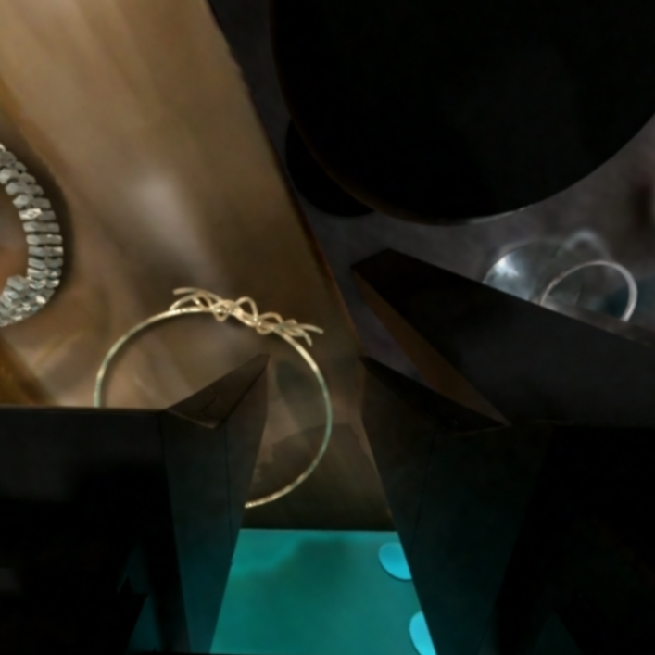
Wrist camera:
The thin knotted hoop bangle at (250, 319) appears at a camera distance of 100 mm.
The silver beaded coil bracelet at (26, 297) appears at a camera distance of 86 mm.
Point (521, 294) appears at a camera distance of 1126 mm.
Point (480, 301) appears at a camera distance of 505 mm.
